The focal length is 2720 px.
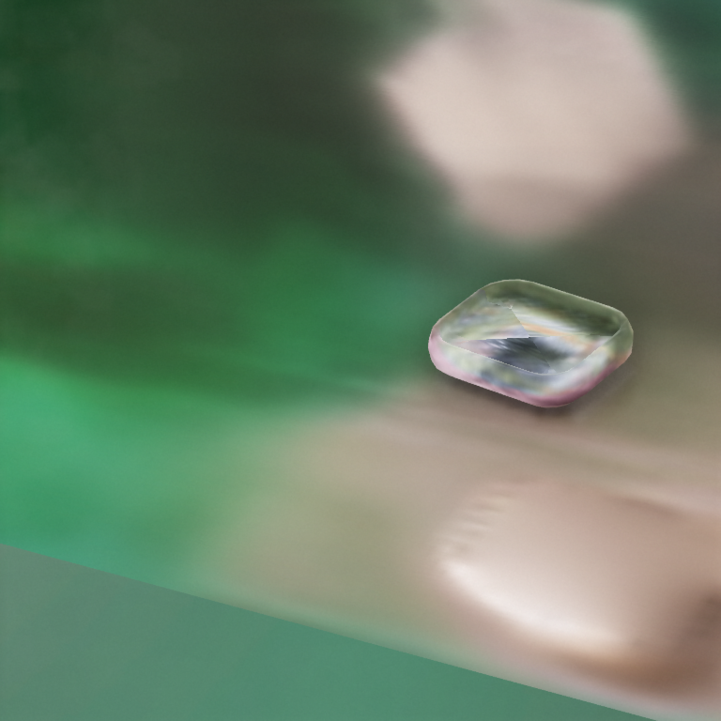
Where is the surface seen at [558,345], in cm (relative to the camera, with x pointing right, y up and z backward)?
(4.9, 0.4, -67.2)

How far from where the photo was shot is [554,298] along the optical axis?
688mm

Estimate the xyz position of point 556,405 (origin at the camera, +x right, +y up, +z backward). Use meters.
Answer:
(0.047, -0.011, -0.658)

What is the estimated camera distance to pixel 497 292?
0.694 m

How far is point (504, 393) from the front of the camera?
2.178 ft

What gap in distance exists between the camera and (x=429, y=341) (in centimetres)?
67.8

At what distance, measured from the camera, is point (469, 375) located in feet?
2.193

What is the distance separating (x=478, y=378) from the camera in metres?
0.667

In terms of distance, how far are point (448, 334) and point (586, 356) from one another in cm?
3.7

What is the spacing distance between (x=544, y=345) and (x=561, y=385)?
0.020m

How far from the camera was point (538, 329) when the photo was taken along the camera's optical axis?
67.9cm

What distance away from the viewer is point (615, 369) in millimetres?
669

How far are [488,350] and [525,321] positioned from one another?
16 millimetres

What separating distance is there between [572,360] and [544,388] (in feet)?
0.048

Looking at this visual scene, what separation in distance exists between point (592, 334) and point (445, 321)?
3.7cm

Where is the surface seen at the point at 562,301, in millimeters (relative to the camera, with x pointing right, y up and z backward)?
(51, 15, -687)

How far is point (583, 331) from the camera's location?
2.220 ft
